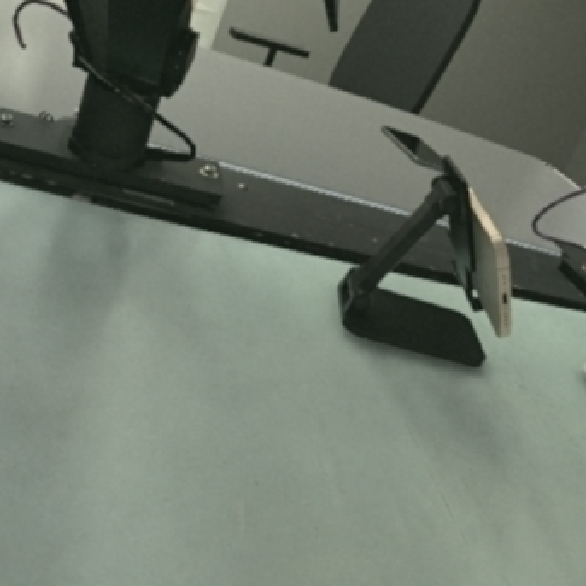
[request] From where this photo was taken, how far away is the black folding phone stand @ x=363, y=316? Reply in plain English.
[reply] Seen from the camera, the black folding phone stand @ x=363, y=316 lies at a depth of 45.1 centimeters.
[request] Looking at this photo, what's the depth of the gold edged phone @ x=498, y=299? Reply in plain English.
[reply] The estimated depth of the gold edged phone @ x=498, y=299 from the camera is 37.7 centimeters.
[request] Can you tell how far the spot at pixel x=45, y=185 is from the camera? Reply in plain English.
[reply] Relative to the camera, the spot at pixel x=45, y=185 sits at a depth of 45.8 centimeters.
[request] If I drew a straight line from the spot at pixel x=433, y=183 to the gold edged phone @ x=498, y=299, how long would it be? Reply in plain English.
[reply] In the real scene, the spot at pixel x=433, y=183 and the gold edged phone @ x=498, y=299 are separated by 10.3 centimeters, point to point.
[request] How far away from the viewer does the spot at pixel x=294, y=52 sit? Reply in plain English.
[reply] The spot at pixel x=294, y=52 is at a depth of 192.1 centimeters.
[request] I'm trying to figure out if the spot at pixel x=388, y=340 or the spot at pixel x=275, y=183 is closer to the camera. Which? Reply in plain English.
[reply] Checking the spot at pixel x=388, y=340 against the spot at pixel x=275, y=183, the one with less depth is the spot at pixel x=388, y=340.
